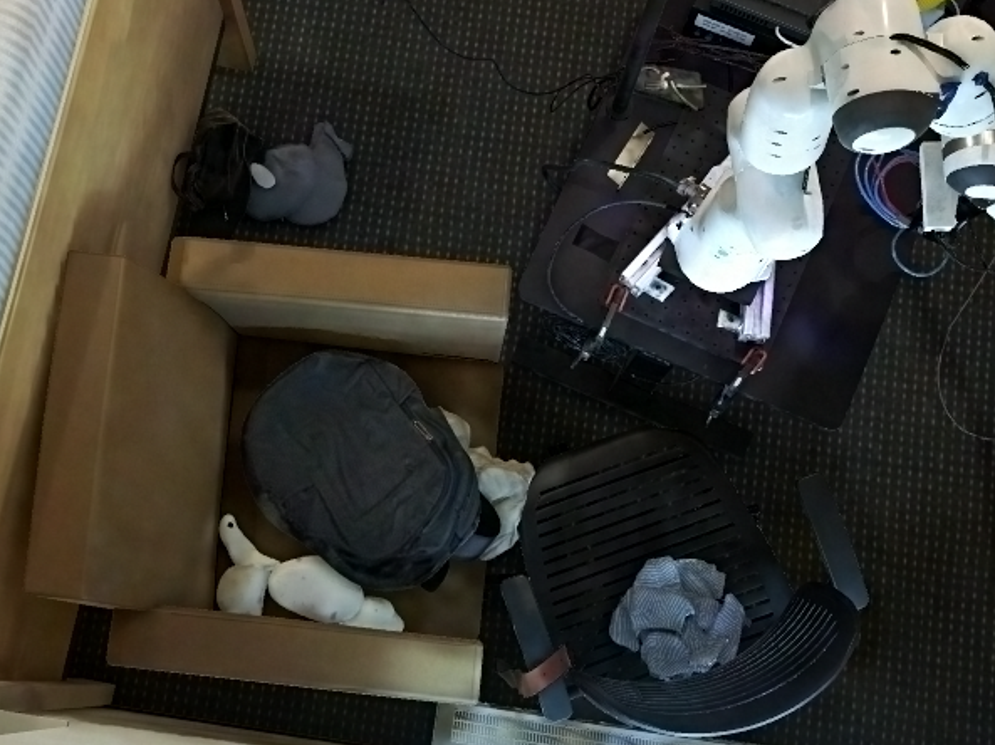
<question>Please identify which of the brown strap at <541, 672> and the handbag at <217, 161> is nearest the camera.
A. the handbag B. the brown strap</question>
<answer>B</answer>
<question>Quick check: width of the dark gray backpack at <346, 445>?
A. 0.32 meters B. 0.47 meters C. 0.69 meters</question>
<answer>B</answer>
